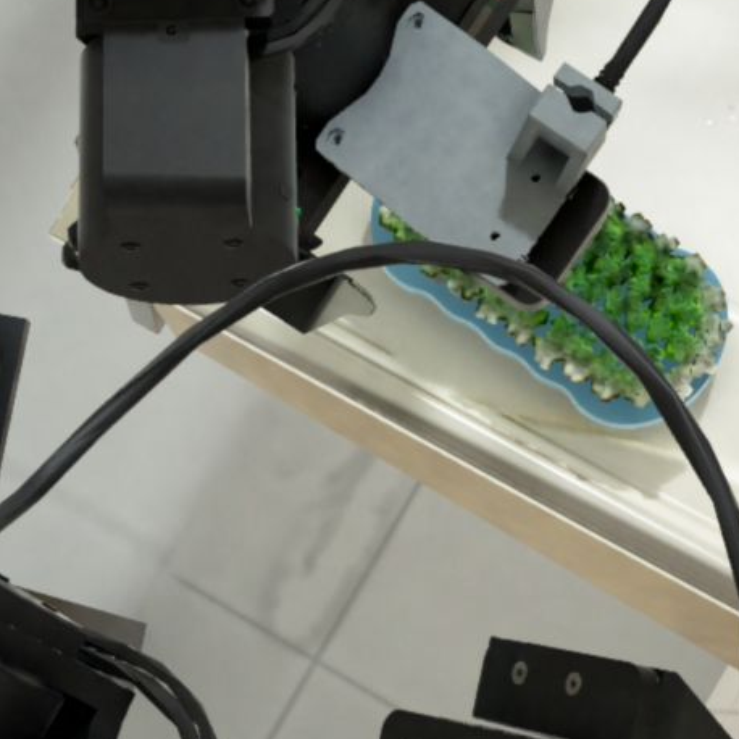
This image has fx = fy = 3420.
Prompt: what depth is pixel (49, 738) at
(Unit: inches)
Response: It's about 27.9 in away.

Prompt: please estimate depth for pixel (417, 128)
(Unit: inches)
Response: Roughly 37.6 in.

Prompt: How far away does pixel (4, 360) sit from the point where this was shot? (Unit: inches)
Response: That's 44.6 in.

Prompt: Which has the larger distance to the camera, pixel (94, 96) or pixel (465, 307)?
Response: It's pixel (465, 307).

